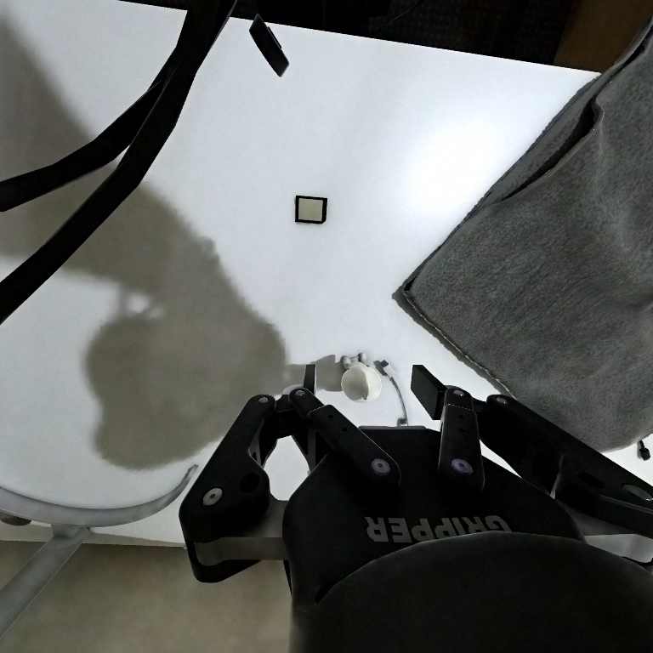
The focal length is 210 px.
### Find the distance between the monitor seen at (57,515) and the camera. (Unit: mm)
342

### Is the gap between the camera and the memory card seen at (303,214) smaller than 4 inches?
No

